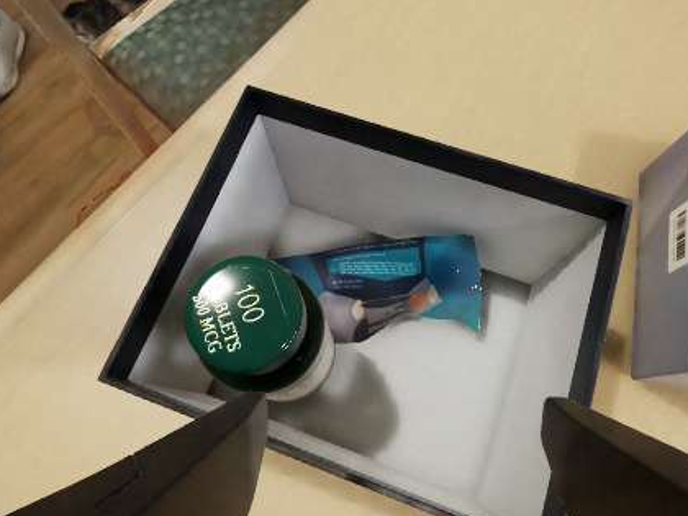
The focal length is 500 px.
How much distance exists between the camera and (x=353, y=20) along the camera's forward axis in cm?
33.8

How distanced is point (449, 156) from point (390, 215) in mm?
73

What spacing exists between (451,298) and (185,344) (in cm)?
12.9

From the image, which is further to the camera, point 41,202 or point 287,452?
point 41,202

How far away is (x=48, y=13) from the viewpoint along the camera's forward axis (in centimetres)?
66.1

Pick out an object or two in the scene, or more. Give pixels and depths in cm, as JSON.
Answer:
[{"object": "snack bar wrapper", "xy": [434, 287], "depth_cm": 25.0}]

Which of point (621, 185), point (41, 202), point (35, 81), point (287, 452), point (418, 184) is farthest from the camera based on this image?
point (35, 81)

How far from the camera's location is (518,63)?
32.3 centimetres

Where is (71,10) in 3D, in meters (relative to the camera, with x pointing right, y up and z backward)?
(-0.687, 0.625, -1.290)

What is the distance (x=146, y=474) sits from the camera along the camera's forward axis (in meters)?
0.067

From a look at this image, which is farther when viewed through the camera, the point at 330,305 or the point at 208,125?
the point at 208,125

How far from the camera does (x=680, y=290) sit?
0.225 meters

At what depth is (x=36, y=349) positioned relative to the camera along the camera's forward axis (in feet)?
0.905

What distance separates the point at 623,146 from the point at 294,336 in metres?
0.251

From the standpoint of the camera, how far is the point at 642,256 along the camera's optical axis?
10.61 inches

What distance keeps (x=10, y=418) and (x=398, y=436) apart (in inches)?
8.00

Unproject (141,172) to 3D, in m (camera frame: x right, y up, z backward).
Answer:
(-0.123, 0.052, -0.308)

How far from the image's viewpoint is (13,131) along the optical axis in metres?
1.231
